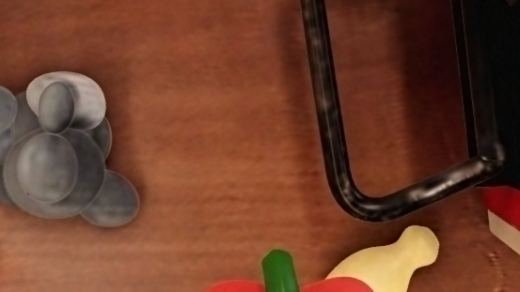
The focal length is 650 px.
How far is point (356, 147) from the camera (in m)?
0.251
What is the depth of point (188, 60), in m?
0.251
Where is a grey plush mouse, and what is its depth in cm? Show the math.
Position in the image: (51, 169)
Opposite edges: (54, 72), (54, 219)
Span in pixels = 219 - 72 = 147 px
True span ≈ 5.1 cm
Depth = focal length · true span / span in pixels = 650 · 5.1 / 147 = 22.6 cm
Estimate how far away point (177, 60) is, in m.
0.251
